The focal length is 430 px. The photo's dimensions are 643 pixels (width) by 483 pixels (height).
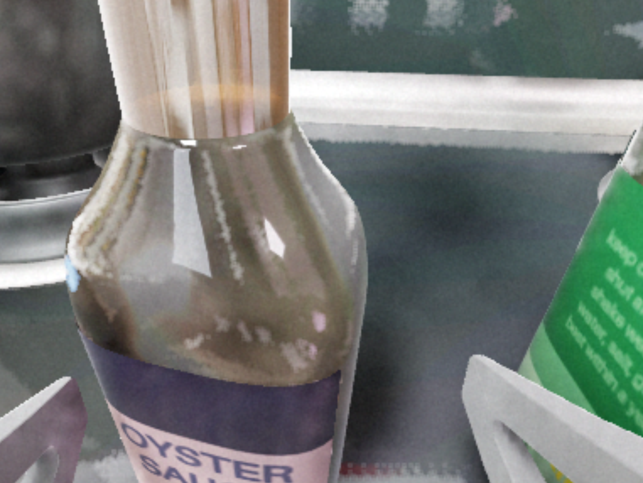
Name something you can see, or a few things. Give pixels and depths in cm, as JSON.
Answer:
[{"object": "oyster sauce bottle", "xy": [237, 404], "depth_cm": 8.9}]

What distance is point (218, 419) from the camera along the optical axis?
0.306 feet

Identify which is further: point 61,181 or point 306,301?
point 61,181

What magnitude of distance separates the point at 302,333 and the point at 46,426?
0.056 m

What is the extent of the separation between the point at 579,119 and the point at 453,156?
0.170 m

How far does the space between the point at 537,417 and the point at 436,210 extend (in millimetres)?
240

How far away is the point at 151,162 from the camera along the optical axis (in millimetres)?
71

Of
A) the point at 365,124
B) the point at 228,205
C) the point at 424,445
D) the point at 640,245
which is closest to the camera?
the point at 228,205

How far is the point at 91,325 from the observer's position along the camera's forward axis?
0.086 metres

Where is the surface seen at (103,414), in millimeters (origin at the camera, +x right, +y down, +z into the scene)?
(-89, 71, 169)

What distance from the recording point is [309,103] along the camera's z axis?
0.474m

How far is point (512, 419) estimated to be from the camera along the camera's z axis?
0.299 feet

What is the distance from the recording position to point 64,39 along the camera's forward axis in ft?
0.591

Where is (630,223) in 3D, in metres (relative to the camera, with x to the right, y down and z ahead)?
(0.069, -0.004, 0.103)

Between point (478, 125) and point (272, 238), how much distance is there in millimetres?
428

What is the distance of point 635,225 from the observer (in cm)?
10.2

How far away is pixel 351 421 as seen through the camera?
0.571 ft

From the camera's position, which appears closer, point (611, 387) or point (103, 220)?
point (103, 220)
